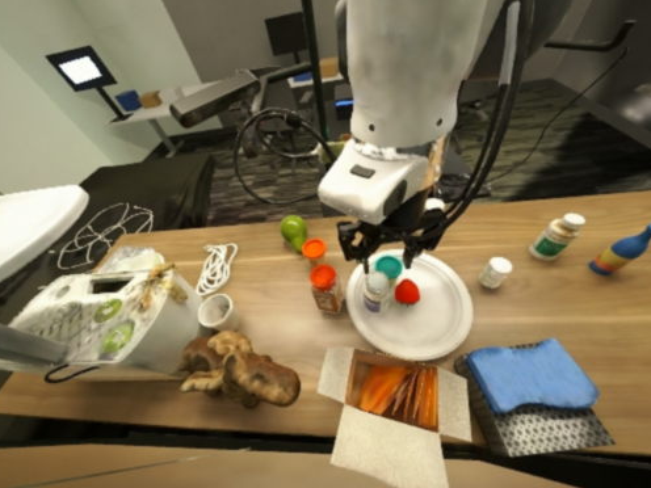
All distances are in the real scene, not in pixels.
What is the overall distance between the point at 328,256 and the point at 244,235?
249 millimetres

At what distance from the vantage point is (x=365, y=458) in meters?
0.225

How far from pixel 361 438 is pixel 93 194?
61.02 inches

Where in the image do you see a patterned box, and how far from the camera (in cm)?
[499, 430], 26.2 cm

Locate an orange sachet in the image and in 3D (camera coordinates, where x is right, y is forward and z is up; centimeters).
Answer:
(377,377), at (7.7, 33.8, -19.9)

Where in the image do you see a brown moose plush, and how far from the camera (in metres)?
(232,366), 0.249 metres

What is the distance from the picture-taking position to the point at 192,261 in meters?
0.586

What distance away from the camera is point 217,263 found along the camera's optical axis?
54.8 cm

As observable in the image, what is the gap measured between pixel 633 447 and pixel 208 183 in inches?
57.41

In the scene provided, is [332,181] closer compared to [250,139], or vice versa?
[332,181]

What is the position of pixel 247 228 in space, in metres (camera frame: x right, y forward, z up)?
(-0.219, 0.634, 0.041)

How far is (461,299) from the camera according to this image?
40.3cm

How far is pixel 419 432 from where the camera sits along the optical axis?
0.254 m

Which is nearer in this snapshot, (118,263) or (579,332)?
(579,332)

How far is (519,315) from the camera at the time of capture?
392 millimetres

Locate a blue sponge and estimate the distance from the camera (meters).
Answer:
(559,386), 0.262 meters

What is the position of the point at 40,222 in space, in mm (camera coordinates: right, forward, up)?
(-281, 221, 21)

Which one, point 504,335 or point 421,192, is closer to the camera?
point 421,192

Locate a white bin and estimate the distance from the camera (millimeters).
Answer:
[134,331], 316 millimeters

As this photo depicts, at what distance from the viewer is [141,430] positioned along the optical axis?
4.175 ft

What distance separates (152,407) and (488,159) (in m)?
0.569

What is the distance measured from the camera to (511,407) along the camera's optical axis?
10.09 inches
